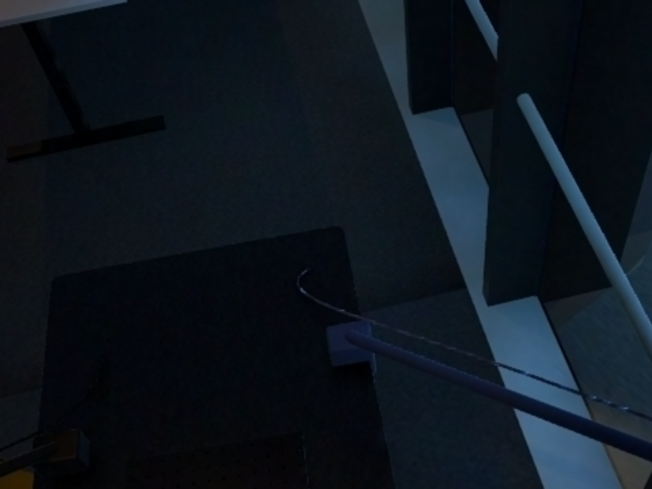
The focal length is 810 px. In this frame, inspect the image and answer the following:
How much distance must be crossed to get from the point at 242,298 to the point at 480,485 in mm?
1132

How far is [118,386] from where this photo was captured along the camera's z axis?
151.2 centimetres

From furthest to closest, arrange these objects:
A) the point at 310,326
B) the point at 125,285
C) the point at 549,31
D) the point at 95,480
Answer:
the point at 549,31
the point at 125,285
the point at 310,326
the point at 95,480

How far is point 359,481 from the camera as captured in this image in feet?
4.411

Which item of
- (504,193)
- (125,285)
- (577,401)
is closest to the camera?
(125,285)

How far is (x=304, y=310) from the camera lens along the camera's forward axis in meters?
1.568

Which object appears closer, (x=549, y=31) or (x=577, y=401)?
(x=549, y=31)

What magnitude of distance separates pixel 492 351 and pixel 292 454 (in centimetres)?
136.1

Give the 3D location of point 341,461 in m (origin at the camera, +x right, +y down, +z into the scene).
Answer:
(0.027, 0.367, 1.370)

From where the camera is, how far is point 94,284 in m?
1.666

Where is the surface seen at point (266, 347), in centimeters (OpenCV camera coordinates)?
(-11.1, 19.3, 152.7)

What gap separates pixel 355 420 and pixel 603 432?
0.465 metres

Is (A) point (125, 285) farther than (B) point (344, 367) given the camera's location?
Yes

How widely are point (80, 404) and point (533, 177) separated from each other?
4.460 feet

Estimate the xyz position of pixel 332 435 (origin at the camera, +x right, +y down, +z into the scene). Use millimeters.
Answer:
(11, 330, 1401)

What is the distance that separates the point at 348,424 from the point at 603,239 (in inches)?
27.34

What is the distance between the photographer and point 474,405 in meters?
2.500

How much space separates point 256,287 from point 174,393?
26.3cm

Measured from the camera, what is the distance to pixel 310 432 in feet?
4.624

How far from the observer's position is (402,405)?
253.1cm

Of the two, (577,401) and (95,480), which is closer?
(95,480)

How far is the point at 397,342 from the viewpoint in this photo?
2673 millimetres

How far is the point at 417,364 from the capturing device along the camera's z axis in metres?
1.329
